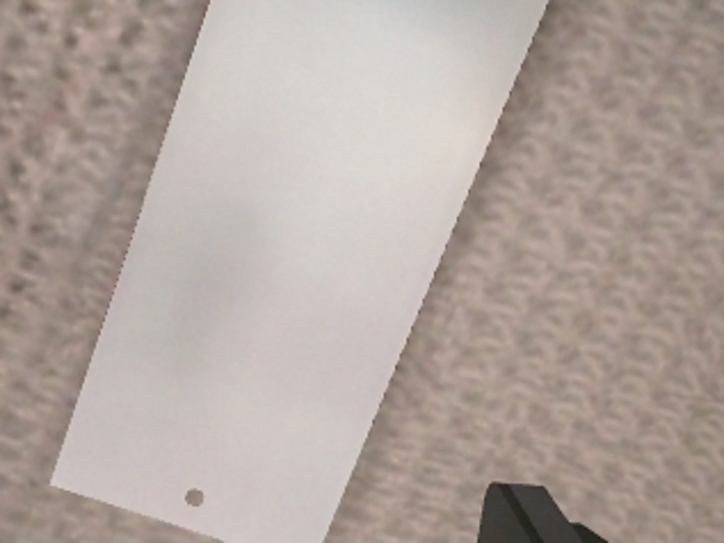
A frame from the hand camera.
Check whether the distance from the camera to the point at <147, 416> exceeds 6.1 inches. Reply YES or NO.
YES
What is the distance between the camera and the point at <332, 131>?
8.8 inches
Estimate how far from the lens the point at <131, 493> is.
9.3 inches
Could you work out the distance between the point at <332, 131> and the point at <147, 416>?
2.9 inches
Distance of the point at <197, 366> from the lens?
9.1 inches
